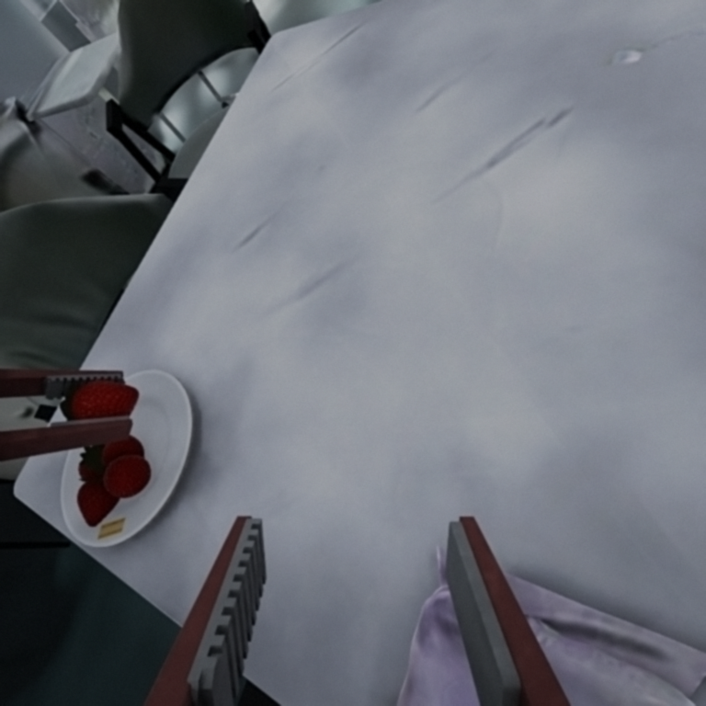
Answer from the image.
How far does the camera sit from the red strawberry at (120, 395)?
25.6 centimetres

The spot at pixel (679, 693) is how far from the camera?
15.5 centimetres

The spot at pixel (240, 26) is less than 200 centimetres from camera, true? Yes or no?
yes

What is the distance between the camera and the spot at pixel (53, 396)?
25.8 centimetres

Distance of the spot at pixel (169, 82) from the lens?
126.4 centimetres

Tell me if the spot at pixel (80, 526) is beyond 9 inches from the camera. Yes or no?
yes

